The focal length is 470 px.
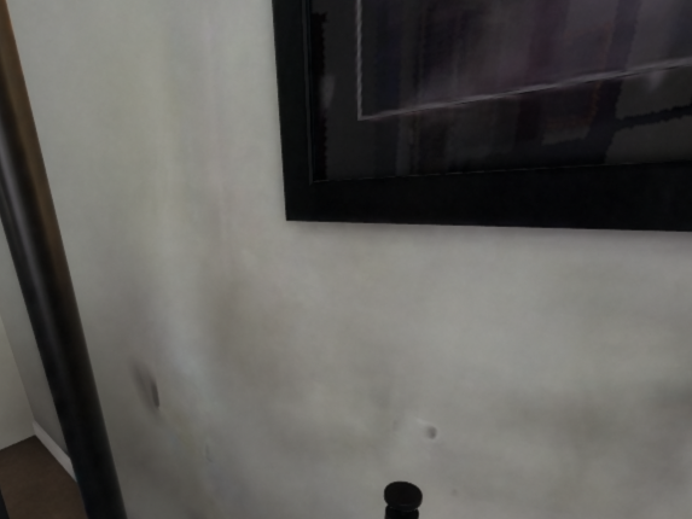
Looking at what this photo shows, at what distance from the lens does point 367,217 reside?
543 mm

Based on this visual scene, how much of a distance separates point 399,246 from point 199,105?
363 mm

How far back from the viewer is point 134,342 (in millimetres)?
1011

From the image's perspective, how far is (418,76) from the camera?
49.9 centimetres

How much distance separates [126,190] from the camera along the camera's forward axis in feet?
2.868

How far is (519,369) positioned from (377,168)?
239mm

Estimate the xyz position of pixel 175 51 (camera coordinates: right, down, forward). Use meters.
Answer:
(-0.258, -0.290, 0.705)

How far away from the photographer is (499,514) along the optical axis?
0.544m

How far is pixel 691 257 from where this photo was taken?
1.408 ft

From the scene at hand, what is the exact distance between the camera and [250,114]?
64.4cm

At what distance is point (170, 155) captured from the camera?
76.3cm

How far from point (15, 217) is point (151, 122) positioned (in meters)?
0.607

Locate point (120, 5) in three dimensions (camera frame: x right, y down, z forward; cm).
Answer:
(-36.7, -39.1, 76.0)

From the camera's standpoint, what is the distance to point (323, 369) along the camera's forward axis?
0.657m

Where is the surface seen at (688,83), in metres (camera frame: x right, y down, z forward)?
(0.188, -0.094, 0.405)
